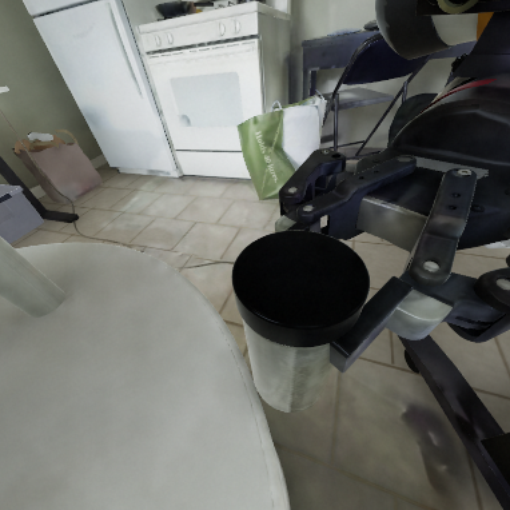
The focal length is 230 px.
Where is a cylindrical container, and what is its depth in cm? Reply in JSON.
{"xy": [311, 371], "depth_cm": 8.4}
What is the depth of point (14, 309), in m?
0.214
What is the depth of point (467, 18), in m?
0.163
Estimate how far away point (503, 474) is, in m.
0.432
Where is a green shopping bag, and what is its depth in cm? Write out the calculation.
Position in the image: (267, 152)
Endpoints: (243, 158), (320, 137)
Apparent span = sqrt((320 - 243)^2 + (158 - 137)^2) = 80 px
Physical span: about 47.7 cm
Depth = focal length * physical span / apparent span = 230 * 47.7 / 80 = 137.1 cm
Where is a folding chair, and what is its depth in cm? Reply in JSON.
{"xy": [373, 70], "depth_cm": 111.1}
